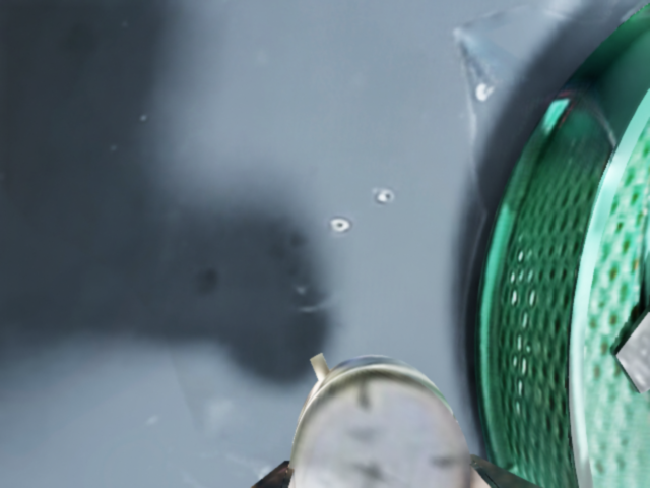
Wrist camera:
Measured from the camera, the farther of pixel x=317, y=429 and pixel x=84, y=2 is pixel x=84, y=2.
Measured from the camera, pixel x=80, y=200 is 0.204 m away.
The real-world distance between pixel x=317, y=429 and pixel x=407, y=158 is approximately 0.110 m.
The distance from the camera to pixel x=87, y=160 is 0.204 m.
The straight-line distance between pixel x=80, y=200 and pixel x=324, y=349 is 0.087 m.
Pixel x=84, y=2 and pixel x=87, y=160 are 0.048 m apart.
The estimated depth of pixel x=524, y=484 from the camera is 0.106 m.
